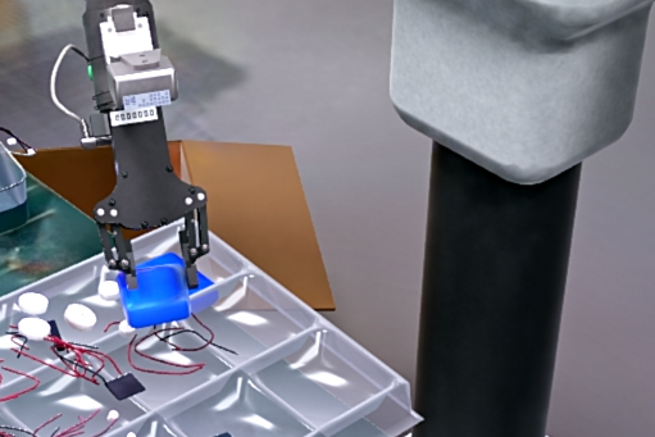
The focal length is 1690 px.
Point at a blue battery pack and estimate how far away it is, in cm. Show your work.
Position in the image: (165, 299)
Edge pixels: (120, 302), (188, 288)
Size in pixels = sqrt((188 - 120)^2 + (302 - 288)^2) = 69 px
Real size ≈ 5.4 cm
Distance = focal length * real size / size in pixels = 1690 * 5.4 / 69 = 132.3 cm
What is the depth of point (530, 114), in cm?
132.6
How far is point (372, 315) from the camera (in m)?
2.644
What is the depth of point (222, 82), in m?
3.236
